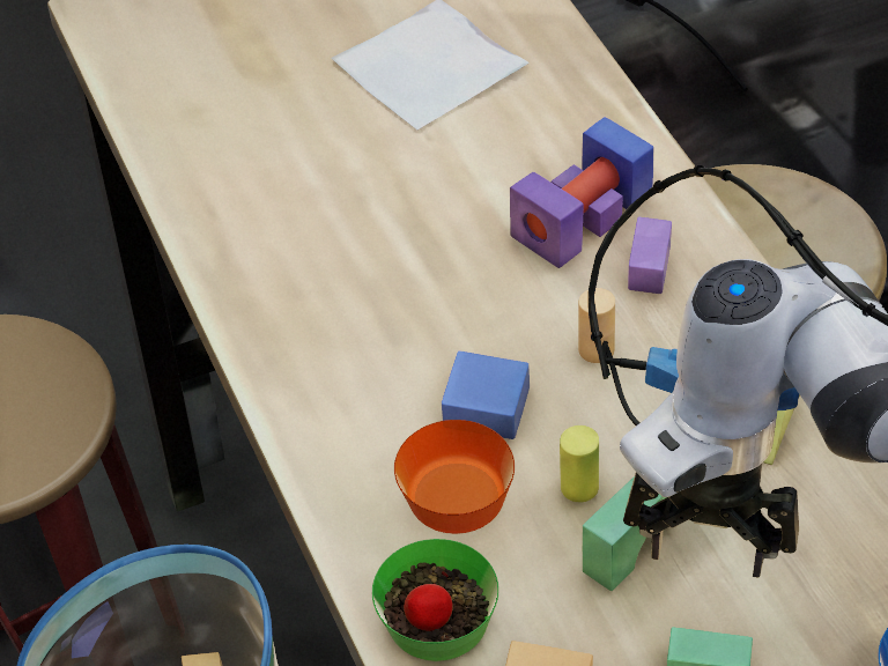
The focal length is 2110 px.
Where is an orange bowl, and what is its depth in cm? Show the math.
Position in the image: (467, 493)
Endpoints: (430, 424), (486, 524)
Size in pixels = sqrt((486 - 430)^2 + (524 - 424)^2) = 115 px
True size ≈ 11.9 cm
Distance from the camera = focal length * true size / size in pixels = 2110 * 11.9 / 115 = 218.3 cm
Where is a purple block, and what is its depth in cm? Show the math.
Position in the image: (569, 208)
Endpoints: (510, 195), (582, 243)
Size in pixels = sqrt((582 - 510)^2 + (243 - 195)^2) = 87 px
True size ≈ 9.7 cm
Distance from the camera = focal length * true size / size in pixels = 2110 * 9.7 / 87 = 235.3 cm
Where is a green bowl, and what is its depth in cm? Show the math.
Position in the image: (421, 550)
Endpoints: (406, 545), (471, 649)
Size in pixels = sqrt((471 - 406)^2 + (649 - 545)^2) = 123 px
True size ≈ 11.8 cm
Distance from the camera = focal length * true size / size in pixels = 2110 * 11.8 / 123 = 202.4 cm
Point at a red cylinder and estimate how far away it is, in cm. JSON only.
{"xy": [591, 182], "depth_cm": 233.2}
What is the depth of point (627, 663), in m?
1.97
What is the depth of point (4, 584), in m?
3.29
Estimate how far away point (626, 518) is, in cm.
187.5
